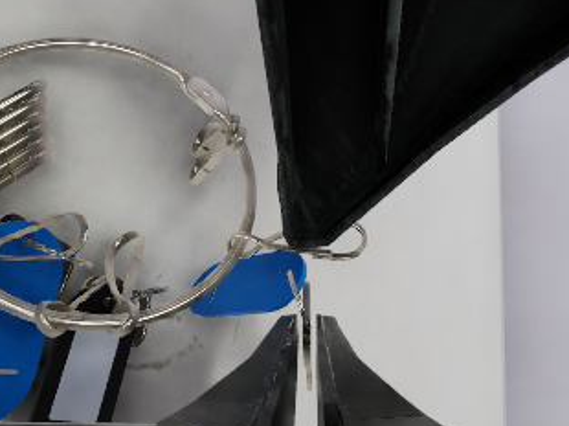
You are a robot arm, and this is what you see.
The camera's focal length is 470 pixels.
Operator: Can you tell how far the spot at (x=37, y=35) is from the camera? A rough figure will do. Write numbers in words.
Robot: fourteen centimetres
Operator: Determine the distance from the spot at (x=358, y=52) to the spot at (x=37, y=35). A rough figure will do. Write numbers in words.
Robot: ten centimetres
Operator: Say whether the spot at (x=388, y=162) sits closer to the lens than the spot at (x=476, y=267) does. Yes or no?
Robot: yes
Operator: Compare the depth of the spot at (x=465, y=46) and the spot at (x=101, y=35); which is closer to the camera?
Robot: the spot at (x=465, y=46)
